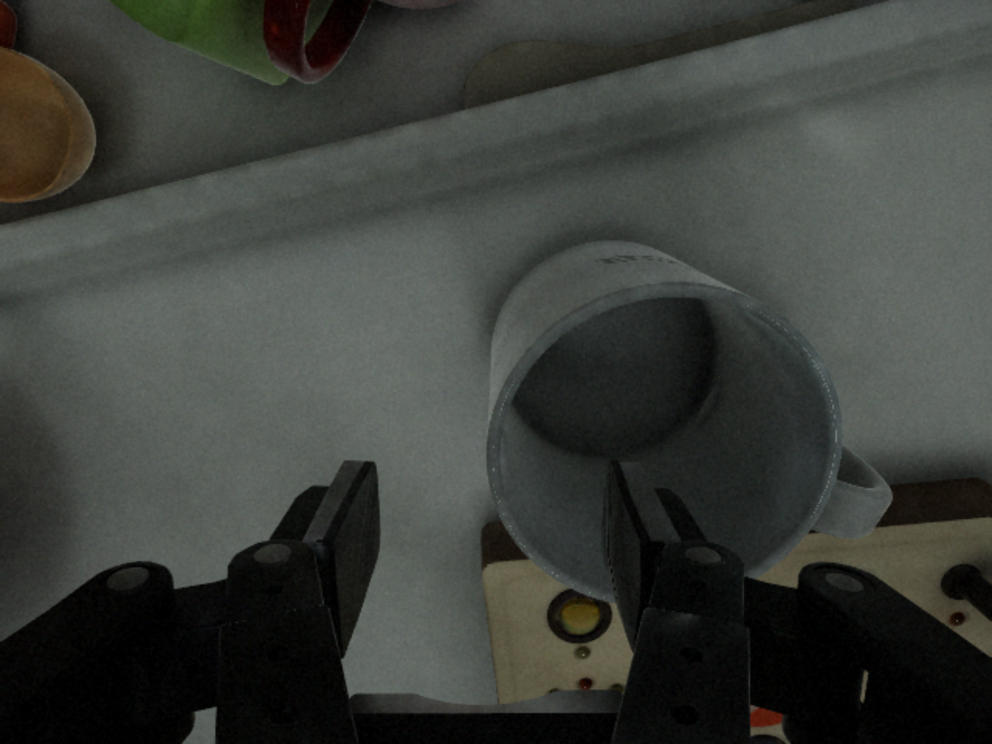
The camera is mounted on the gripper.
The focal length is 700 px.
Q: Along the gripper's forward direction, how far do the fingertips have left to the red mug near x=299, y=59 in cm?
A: 5 cm
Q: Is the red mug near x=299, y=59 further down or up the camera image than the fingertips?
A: up
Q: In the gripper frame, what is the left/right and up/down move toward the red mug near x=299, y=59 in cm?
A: 5 cm left, then 10 cm up
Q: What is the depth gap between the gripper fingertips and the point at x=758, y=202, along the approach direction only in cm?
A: 11 cm
